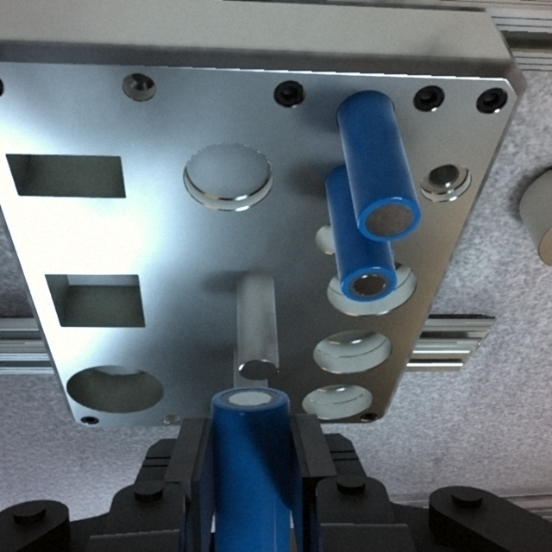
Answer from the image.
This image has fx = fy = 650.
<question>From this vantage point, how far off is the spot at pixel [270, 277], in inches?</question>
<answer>10.8</answer>
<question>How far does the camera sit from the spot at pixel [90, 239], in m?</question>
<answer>0.253</answer>
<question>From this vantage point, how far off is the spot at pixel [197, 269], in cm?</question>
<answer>27.0</answer>
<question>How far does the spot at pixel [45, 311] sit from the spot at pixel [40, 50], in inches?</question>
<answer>5.1</answer>
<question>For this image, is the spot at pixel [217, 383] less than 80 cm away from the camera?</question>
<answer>Yep.</answer>
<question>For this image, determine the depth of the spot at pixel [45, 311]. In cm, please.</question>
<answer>28.7</answer>
